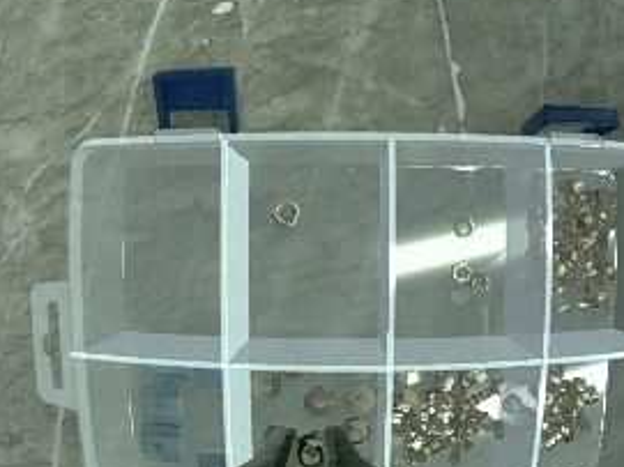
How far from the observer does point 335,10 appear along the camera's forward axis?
7.20 inches

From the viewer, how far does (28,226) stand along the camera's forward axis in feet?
0.620

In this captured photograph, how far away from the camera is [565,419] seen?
171mm

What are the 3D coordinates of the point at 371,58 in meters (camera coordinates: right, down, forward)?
(0.022, -0.065, 0.182)

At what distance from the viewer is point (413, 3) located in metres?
0.181

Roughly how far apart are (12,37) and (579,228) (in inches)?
9.80

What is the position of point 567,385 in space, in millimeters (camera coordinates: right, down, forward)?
(96, 58, 171)

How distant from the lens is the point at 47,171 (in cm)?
18.8

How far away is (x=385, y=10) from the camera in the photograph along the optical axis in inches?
7.16

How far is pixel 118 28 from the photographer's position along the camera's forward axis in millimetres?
187

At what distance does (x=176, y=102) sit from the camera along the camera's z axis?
0.156 metres

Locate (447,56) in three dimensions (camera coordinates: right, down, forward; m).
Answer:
(0.051, -0.067, 0.181)

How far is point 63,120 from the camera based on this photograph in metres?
0.188
